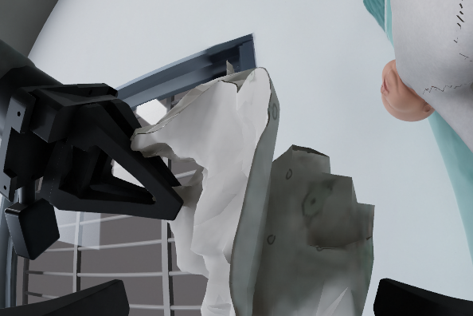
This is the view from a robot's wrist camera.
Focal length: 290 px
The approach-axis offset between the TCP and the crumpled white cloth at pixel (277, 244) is 6 cm.
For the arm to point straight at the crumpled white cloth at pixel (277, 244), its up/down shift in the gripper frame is 1 cm down.
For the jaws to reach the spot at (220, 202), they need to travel 1 cm to the left, 2 cm up and 4 cm forward.
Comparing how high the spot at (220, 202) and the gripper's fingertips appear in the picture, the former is higher.
